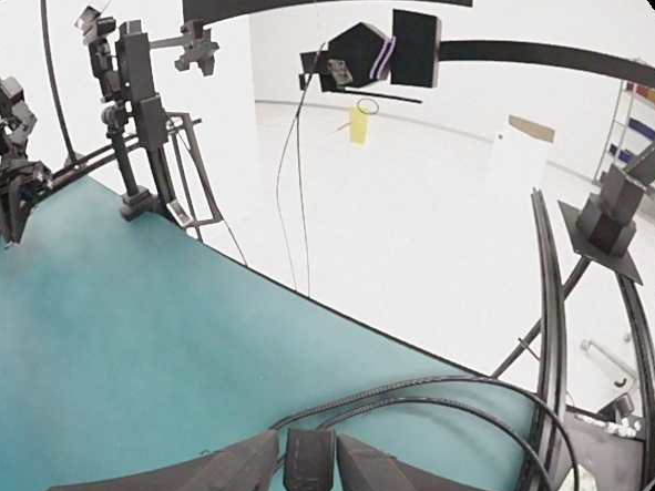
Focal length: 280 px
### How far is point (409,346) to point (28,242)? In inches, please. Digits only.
23.5

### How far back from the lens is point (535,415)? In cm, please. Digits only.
14.2

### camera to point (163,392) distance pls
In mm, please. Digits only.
163

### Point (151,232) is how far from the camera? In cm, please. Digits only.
30.9

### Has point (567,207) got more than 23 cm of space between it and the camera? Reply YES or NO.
YES

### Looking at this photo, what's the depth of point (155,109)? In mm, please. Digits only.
247

